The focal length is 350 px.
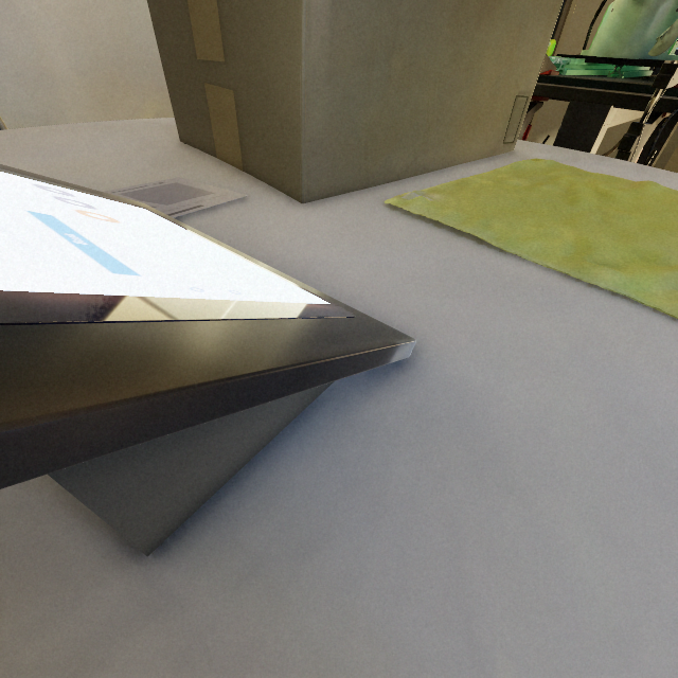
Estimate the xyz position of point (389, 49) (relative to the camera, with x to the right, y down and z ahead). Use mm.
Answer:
(52, -301, 360)

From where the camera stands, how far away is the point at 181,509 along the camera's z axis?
0.418ft

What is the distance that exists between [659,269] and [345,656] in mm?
354

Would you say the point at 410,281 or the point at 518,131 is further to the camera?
the point at 518,131

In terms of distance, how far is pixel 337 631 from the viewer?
11.0 centimetres

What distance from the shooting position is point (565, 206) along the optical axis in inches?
15.31

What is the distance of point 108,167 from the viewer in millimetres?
463

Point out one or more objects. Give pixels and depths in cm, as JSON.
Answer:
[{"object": "yellow towel", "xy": [558, 210], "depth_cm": 38.0}]

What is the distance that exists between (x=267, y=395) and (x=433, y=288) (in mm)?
200

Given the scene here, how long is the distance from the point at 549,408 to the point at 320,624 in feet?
0.482

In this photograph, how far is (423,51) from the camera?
0.390 meters

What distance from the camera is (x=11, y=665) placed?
0.102 m

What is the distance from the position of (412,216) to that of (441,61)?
209 mm

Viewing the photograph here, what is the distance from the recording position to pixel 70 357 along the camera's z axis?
67mm

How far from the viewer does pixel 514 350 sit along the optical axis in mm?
215

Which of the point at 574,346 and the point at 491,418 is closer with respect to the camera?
the point at 491,418

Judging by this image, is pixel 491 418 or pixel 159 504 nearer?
pixel 159 504

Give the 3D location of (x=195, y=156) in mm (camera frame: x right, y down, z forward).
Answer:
(-216, -275, 521)
